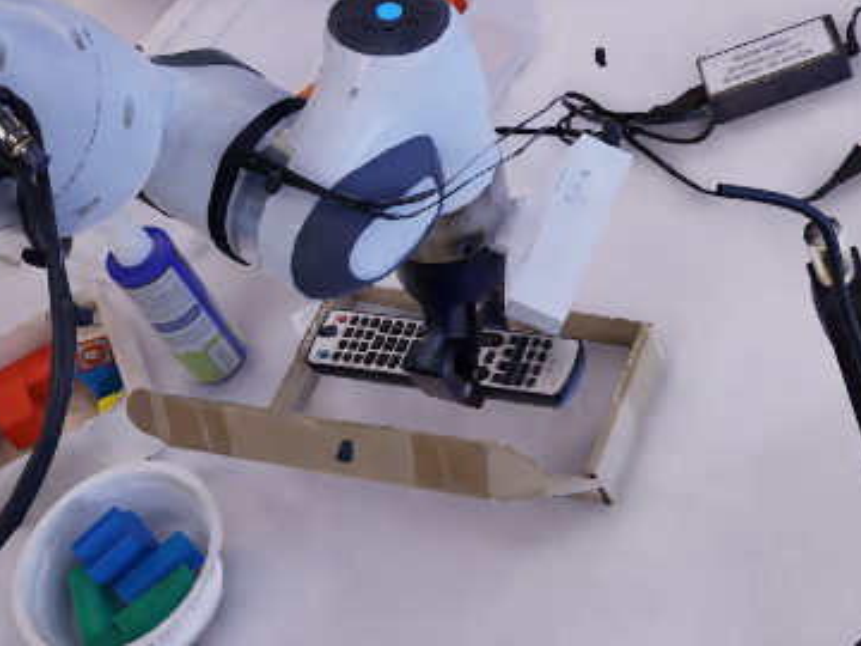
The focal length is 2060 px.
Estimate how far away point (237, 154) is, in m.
1.12
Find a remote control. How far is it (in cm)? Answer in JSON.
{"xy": [505, 379], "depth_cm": 137.9}
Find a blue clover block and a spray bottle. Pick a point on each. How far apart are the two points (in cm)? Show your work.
Blue clover block: at (113, 539), depth ≈ 141.2 cm
Spray bottle: at (197, 324), depth ≈ 150.4 cm
Gap in the image plane ≈ 14.7 cm
Depth gap = 150.4 - 141.2 = 9.2 cm
Total distance = sqrt(gap in the image plane^2 + depth gap^2) = sqrt(14.7^2 + 9.2^2) = 17.3 cm
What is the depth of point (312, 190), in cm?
110.0
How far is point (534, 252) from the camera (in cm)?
123.8
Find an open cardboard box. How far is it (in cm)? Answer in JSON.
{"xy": [214, 431], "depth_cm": 132.1}
